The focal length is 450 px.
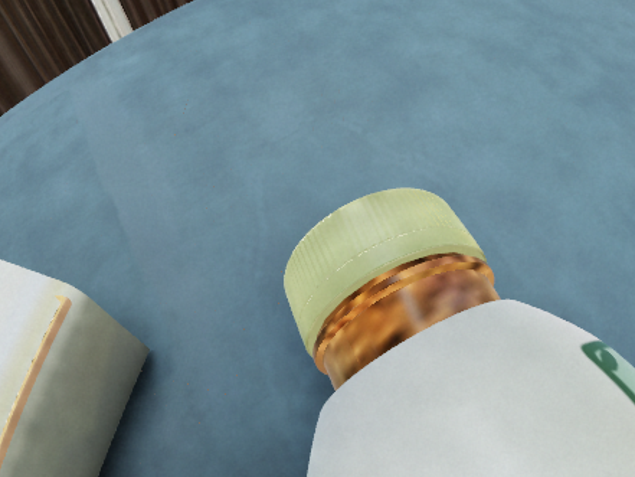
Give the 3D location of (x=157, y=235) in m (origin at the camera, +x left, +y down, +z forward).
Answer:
(0.059, -0.002, 0.157)

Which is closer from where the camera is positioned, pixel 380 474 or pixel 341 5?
pixel 380 474

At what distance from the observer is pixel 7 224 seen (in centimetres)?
18.2

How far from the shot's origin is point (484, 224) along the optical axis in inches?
5.36

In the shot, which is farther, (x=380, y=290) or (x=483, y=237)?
(x=483, y=237)

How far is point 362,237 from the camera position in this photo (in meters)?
0.076

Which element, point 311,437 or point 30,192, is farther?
point 30,192

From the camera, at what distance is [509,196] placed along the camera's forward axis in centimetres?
14.1

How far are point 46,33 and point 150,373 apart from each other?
2.457 ft

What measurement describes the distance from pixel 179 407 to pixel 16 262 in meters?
0.111

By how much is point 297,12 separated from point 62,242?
0.608 ft

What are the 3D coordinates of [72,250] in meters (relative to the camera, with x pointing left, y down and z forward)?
(0.099, 0.003, 0.161)

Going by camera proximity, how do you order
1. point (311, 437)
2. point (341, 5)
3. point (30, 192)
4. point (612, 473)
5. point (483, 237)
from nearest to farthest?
point (612, 473) → point (311, 437) → point (483, 237) → point (30, 192) → point (341, 5)

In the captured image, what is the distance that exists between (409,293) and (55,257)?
152 millimetres

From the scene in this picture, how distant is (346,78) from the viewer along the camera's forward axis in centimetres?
19.4

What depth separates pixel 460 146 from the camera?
0.158 metres

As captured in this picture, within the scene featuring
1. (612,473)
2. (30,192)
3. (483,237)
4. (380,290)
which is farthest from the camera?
(30,192)

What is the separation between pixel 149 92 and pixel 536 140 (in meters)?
0.190

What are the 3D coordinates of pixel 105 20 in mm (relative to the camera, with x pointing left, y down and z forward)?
(398, -421, 718)

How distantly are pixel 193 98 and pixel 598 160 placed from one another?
181 millimetres

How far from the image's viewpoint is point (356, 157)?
0.532ft

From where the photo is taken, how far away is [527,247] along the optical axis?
128mm

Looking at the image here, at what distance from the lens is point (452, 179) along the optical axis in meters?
0.149
